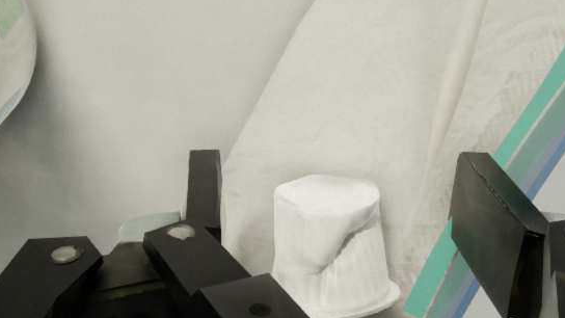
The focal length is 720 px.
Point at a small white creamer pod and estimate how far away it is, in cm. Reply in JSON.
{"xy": [346, 282], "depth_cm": 16.4}
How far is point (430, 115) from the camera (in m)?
0.176
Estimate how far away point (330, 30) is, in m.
0.174
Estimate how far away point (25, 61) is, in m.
0.172
